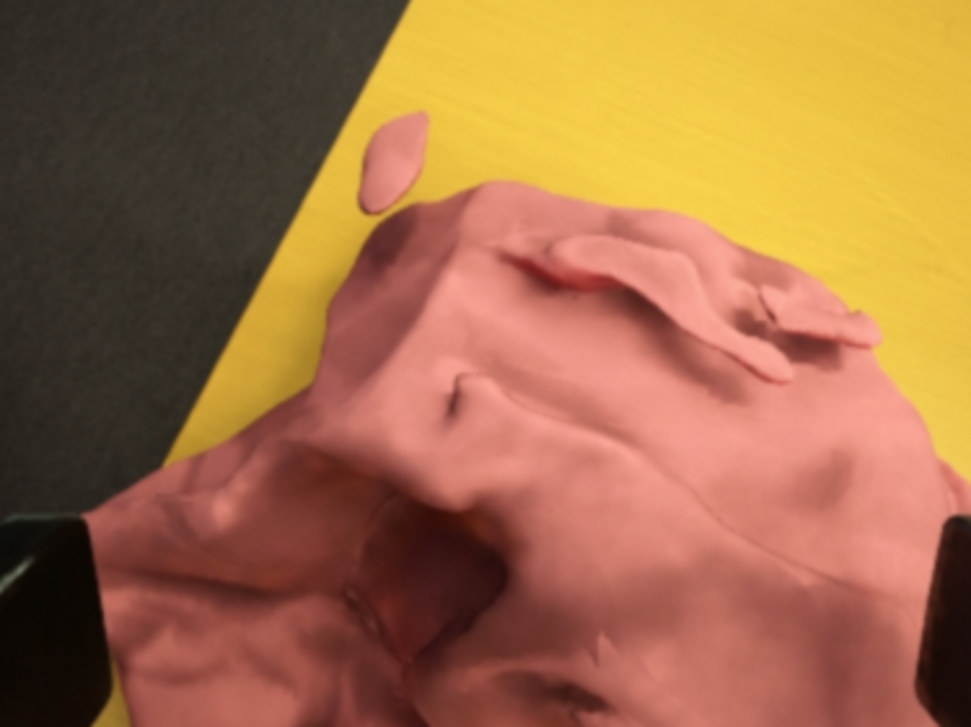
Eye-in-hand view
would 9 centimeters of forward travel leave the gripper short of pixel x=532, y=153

Yes.

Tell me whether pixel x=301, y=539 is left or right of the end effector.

Left.

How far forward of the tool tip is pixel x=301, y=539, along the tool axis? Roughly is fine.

5 centimeters.

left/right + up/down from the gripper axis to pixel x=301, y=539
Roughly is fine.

Left 4 centimeters, then down 2 centimeters.

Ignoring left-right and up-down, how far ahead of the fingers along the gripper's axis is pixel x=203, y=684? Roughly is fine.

7 centimeters.

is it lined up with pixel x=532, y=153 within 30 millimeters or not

No.

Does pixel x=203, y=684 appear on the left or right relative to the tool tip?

Left.

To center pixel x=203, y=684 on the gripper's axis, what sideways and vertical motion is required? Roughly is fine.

Left 7 centimeters, then down 7 centimeters.

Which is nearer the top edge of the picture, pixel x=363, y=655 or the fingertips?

The fingertips.

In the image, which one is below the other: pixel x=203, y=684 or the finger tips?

Pixel x=203, y=684.

